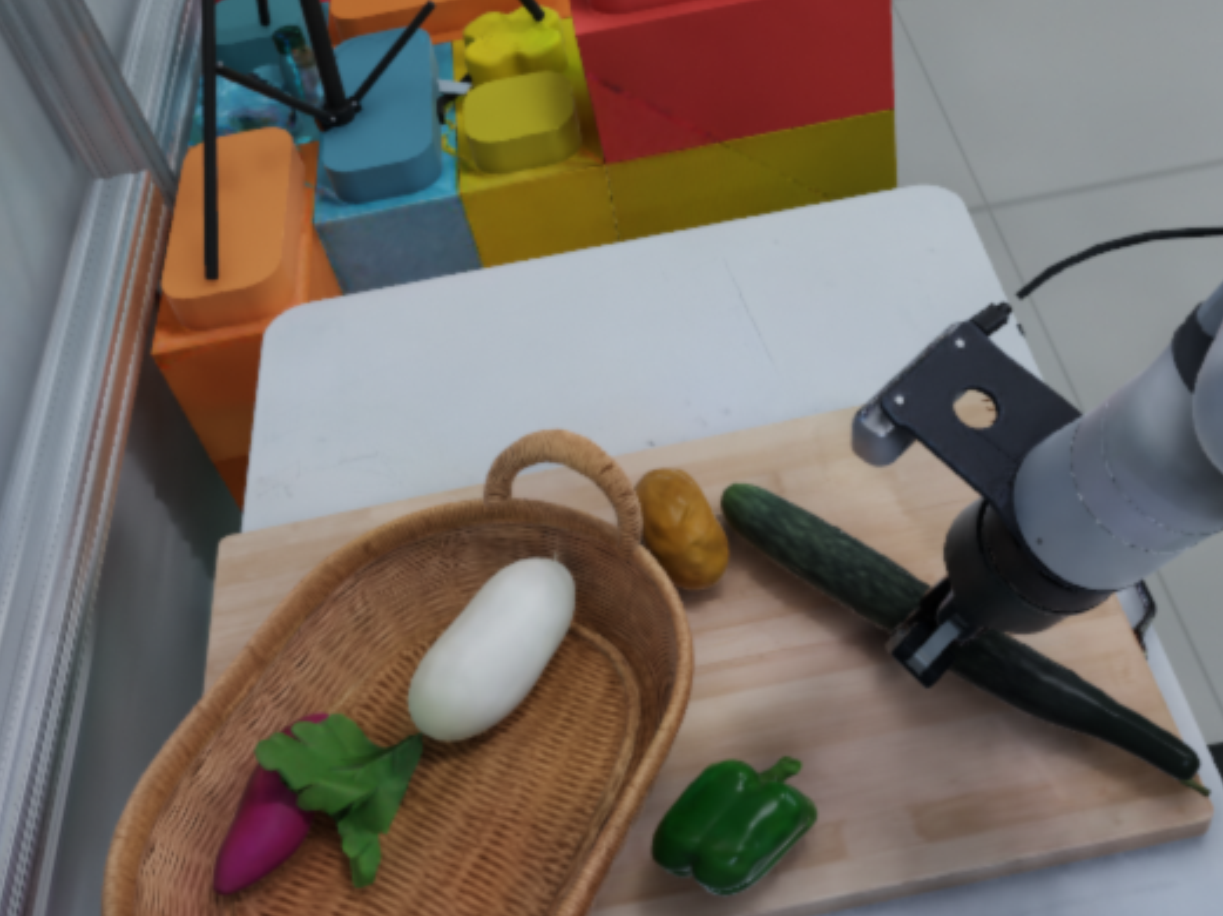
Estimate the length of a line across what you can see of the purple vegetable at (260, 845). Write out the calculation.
Actual size ≈ 5.9 cm
Edges: (242, 889), (286, 787)
Apparent size = √((286 - 242)² + (889 - 787)²) = 111 px
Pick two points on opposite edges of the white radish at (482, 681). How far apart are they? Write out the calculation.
Actual size ≈ 18.6 cm
Edges: (319, 810), (574, 610)
Apparent size = √((574 - 319)² + (810 - 610)²) = 324 px
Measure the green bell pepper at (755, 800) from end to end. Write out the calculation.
Actual size ≈ 8.8 cm
Edges: (681, 875), (797, 759)
Apparent size = √((797 - 681)² + (875 - 759)²) = 164 px
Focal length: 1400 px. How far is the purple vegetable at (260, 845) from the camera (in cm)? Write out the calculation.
Distance from the camera = focal length · actual size / apparent size = 1400 · 5.9 / 111 = 74.4 cm
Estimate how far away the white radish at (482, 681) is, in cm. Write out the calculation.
Distance from the camera = focal length · actual size / apparent size = 1400 · 18.6 / 324 = 80.4 cm
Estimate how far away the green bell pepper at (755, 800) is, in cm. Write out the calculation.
Distance from the camera = focal length · actual size / apparent size = 1400 · 8.8 / 164 = 75.1 cm
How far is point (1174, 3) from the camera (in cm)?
230.1
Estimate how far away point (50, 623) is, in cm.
106.6
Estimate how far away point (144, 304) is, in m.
1.395
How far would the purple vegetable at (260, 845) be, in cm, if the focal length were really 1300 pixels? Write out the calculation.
Distance from the camera = focal length · actual size / apparent size = 1300 · 5.9 / 111 = 69.1 cm
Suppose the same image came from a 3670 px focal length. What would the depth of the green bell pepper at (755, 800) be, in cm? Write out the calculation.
Distance from the camera = focal length · actual size / apparent size = 3670 · 8.8 / 164 = 196.9 cm
